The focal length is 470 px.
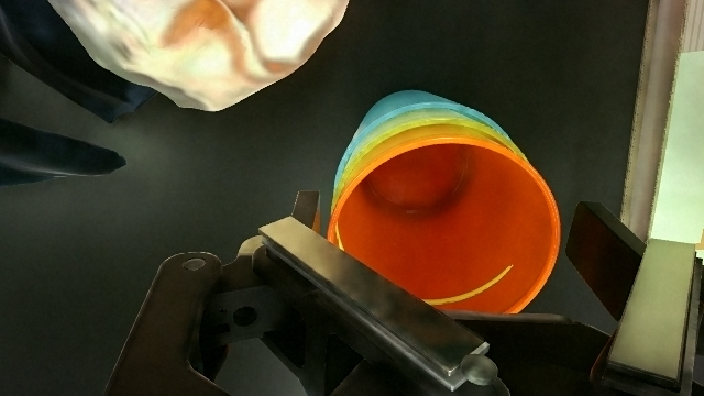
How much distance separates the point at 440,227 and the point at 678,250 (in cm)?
12.7

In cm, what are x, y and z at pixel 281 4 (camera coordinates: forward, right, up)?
(17.5, -2.6, 7.1)

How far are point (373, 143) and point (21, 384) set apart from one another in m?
0.348

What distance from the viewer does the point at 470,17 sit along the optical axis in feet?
0.802

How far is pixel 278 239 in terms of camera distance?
10.6cm

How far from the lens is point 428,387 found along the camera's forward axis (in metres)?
0.075

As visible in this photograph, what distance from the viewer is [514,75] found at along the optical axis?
0.256 metres

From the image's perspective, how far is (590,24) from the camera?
24.5cm

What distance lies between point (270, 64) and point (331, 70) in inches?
2.96

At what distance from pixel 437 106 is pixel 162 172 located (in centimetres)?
17.8

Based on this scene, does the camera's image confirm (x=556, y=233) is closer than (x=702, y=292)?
No

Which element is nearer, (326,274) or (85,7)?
(326,274)

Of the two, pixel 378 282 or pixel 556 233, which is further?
pixel 556 233

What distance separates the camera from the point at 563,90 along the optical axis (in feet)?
0.850

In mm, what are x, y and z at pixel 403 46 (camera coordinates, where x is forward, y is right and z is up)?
(250, 27, 80)

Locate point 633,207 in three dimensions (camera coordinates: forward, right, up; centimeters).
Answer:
(28.0, 16.7, -0.6)

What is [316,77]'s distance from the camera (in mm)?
257

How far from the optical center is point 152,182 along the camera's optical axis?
0.283 metres

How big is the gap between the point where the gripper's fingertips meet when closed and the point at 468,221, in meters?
0.054

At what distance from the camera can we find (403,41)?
0.249 m

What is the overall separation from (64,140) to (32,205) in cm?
10.1

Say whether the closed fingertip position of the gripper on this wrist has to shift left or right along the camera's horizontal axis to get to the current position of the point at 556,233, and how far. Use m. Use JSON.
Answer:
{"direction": "right", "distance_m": 0.035}

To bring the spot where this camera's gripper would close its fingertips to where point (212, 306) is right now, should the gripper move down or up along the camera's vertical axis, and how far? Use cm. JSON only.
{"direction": "down", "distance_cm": 2.2}

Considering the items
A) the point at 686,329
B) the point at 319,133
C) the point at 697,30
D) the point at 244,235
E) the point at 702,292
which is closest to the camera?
the point at 686,329

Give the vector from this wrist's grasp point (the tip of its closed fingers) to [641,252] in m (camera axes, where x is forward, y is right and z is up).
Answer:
(-0.046, 0.046, -0.012)

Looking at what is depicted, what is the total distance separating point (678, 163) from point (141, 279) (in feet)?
1.040

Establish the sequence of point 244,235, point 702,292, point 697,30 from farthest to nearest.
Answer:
point 244,235, point 697,30, point 702,292
